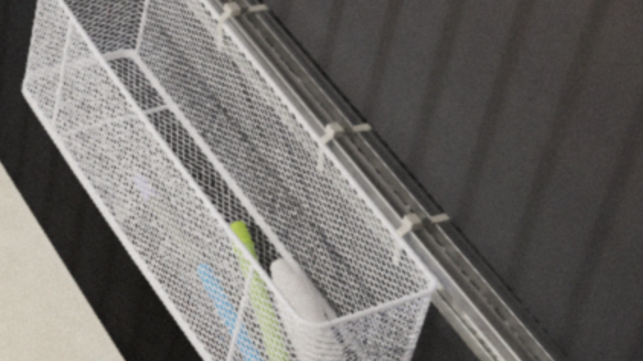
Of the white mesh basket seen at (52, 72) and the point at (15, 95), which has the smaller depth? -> white mesh basket seen at (52, 72)
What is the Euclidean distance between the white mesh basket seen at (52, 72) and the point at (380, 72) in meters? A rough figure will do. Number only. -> 0.3
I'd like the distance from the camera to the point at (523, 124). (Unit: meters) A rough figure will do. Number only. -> 1.2
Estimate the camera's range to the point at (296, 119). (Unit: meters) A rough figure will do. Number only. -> 1.4
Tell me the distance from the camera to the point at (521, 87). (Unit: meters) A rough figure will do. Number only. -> 1.2
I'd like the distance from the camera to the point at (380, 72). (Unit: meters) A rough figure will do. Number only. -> 1.4
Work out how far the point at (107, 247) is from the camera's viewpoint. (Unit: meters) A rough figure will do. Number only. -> 1.8
